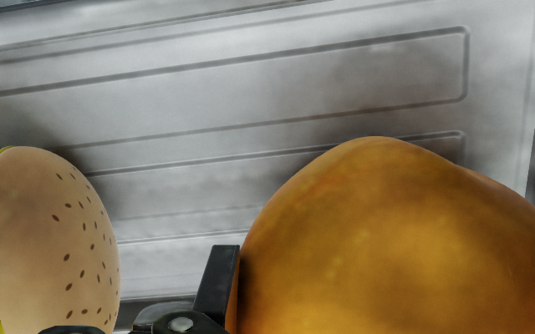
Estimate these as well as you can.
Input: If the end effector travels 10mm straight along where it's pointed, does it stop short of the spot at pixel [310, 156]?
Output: Yes
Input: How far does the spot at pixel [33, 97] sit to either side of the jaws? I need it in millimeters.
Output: left by 105
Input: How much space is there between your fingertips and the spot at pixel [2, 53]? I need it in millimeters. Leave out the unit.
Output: 123
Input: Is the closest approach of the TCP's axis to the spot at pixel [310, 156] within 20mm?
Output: No
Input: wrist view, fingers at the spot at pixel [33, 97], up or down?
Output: up
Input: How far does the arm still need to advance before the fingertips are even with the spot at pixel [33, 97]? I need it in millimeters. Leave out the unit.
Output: 15
